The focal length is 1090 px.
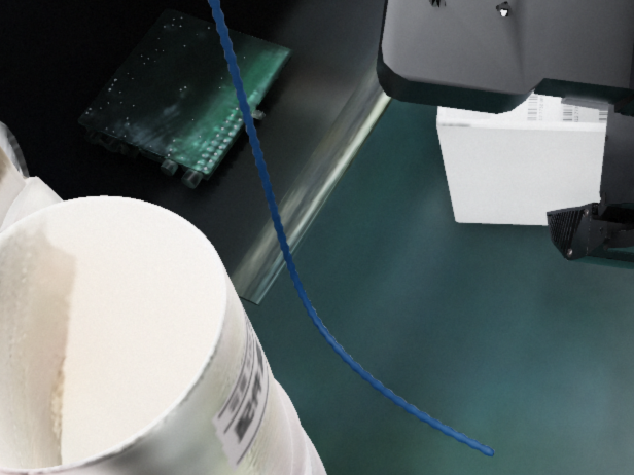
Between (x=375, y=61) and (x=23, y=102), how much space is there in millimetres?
215

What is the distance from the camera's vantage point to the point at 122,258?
30.9 cm

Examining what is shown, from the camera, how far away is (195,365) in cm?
36.4

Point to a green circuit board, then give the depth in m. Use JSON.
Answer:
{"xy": [178, 122], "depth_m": 0.600}

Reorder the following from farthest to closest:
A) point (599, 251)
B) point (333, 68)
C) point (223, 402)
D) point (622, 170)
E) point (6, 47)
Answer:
point (6, 47) > point (333, 68) > point (599, 251) > point (622, 170) > point (223, 402)

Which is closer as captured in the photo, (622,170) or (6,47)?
(622,170)

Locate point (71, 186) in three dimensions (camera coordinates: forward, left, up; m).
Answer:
(0.620, 0.139, 0.029)

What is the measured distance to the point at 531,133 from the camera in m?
0.47

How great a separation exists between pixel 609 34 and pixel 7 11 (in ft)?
1.61

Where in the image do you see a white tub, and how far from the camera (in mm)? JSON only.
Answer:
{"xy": [99, 377], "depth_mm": 349}

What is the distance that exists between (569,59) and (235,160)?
320 mm

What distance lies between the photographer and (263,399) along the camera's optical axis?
293mm

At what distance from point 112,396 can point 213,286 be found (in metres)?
0.08

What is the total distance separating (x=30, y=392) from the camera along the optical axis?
1.053ft

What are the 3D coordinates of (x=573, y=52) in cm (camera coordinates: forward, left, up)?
(31.2, -7.4, 5.3)

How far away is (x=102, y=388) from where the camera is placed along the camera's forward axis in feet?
1.16

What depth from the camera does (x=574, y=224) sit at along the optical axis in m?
0.47

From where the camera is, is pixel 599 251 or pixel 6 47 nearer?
pixel 599 251

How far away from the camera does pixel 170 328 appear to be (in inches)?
13.47
